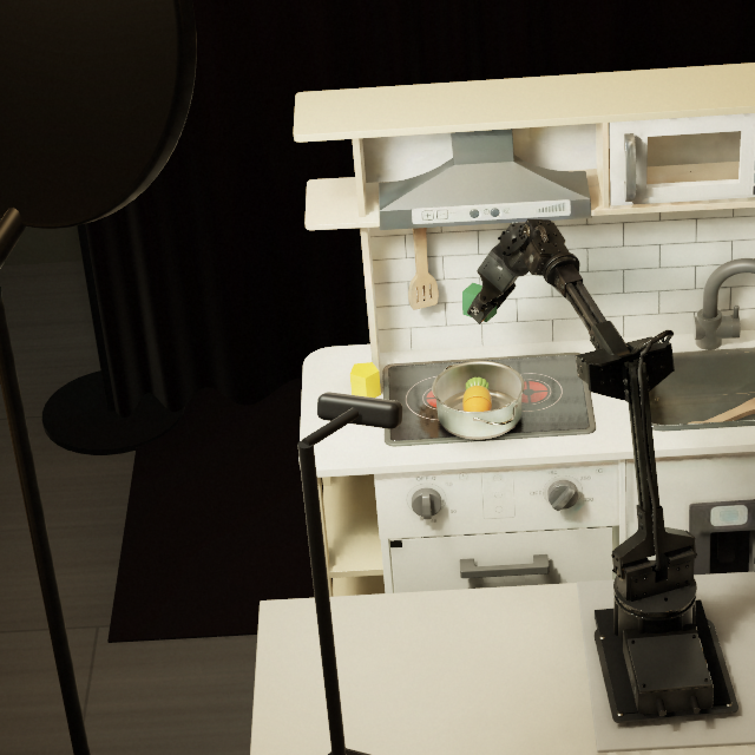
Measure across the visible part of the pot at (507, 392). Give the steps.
True size ≈ 11.1 cm
Opposite edges: (436, 400), (521, 400)
Apparent size = 521 - 436 = 85 px
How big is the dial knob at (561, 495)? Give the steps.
True size ≈ 4.0 cm
Opposite edges: (547, 495), (577, 495)
Apparent size = 577 - 547 = 30 px
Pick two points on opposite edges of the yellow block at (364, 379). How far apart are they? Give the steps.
True size ≈ 3.9 cm
Opposite edges: (350, 379), (379, 379)
Apparent size = 379 - 350 = 29 px
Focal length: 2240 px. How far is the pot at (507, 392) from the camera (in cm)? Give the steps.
Depth = focal length * true size / apparent size = 2240 * 11.1 / 85 = 292.5 cm
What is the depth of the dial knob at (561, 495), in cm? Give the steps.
Depth = focal length * true size / apparent size = 2240 * 4.0 / 30 = 298.7 cm
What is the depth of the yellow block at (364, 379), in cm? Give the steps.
Depth = focal length * true size / apparent size = 2240 * 3.9 / 29 = 301.2 cm
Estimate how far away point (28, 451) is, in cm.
218.0
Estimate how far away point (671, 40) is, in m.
3.723
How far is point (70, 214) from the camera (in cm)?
204.4
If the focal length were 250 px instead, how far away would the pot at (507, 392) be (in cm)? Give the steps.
Depth = focal length * true size / apparent size = 250 * 11.1 / 85 = 32.6 cm
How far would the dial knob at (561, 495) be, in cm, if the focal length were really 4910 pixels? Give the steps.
Depth = focal length * true size / apparent size = 4910 * 4.0 / 30 = 654.7 cm
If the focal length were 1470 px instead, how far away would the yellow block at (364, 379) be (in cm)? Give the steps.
Depth = focal length * true size / apparent size = 1470 * 3.9 / 29 = 197.7 cm
